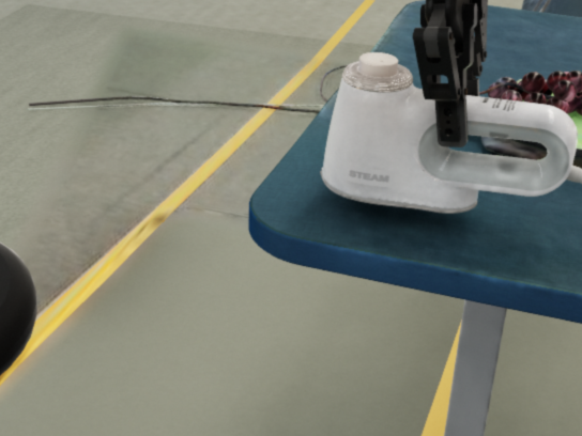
Query: Compared with the white handheld steamer at 403,158, is pixel 567,24 farther from the camera?
Result: Yes
Query: Check whether the distance from the camera to pixel 349,188 exceeds 1.2 meters.
Result: No
Query: Compare the depth of pixel 487,362 and pixel 289,209. Which is farther?
Result: Looks like pixel 487,362.
